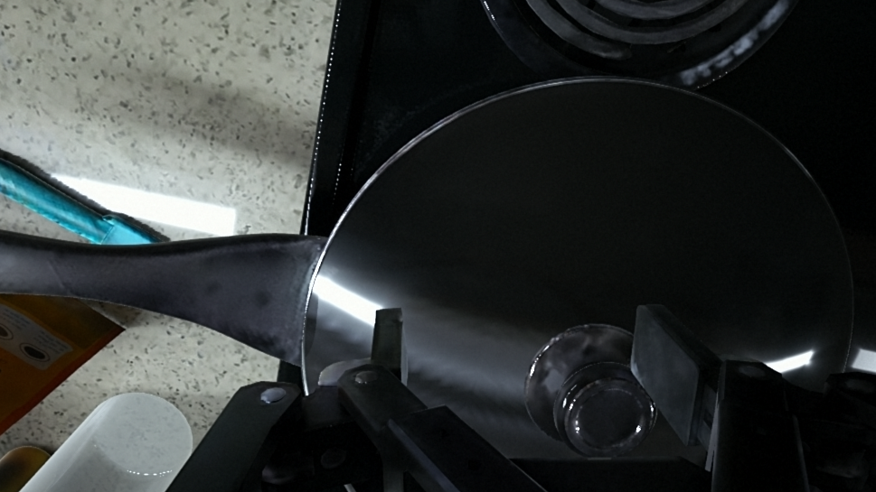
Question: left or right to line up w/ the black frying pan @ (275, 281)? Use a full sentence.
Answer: In this image, the black frying pan @ (275, 281) sits on the gripper's left.

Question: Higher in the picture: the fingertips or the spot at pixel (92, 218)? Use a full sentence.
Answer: In the picture, the spot at pixel (92, 218) appears higher than the fingertips.

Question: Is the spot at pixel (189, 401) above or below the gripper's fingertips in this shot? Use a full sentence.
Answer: In the shot, the spot at pixel (189, 401) is below the gripper's fingertips.

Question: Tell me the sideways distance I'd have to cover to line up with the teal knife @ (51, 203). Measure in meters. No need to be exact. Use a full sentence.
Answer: Measured sideways from the fingers, the position of the teal knife @ (51, 203) is 0.25 m left.

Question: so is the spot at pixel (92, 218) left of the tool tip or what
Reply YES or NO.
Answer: YES

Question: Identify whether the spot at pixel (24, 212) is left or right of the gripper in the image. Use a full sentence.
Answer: Relative to the end effector, the spot at pixel (24, 212) falls on the left.

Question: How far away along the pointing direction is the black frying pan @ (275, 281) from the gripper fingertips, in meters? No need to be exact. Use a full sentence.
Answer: The forward offset of the black frying pan @ (275, 281) from the gripper's fingertips along the gripper's pointing direction is 0.09 m.

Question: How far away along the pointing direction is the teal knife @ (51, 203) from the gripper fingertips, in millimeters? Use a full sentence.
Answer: The remaining forward travel before the fingers are even with the teal knife @ (51, 203) is 194 mm.

